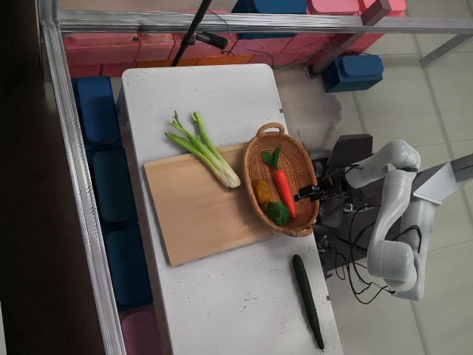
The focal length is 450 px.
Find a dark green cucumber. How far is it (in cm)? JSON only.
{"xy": [313, 325], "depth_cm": 154.7}
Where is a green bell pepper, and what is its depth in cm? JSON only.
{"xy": [277, 213], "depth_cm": 151.5}
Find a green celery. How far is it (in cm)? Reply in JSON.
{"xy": [230, 179], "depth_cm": 153.7}
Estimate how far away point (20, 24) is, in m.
2.035
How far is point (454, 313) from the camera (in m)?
2.504
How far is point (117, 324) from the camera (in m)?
1.389
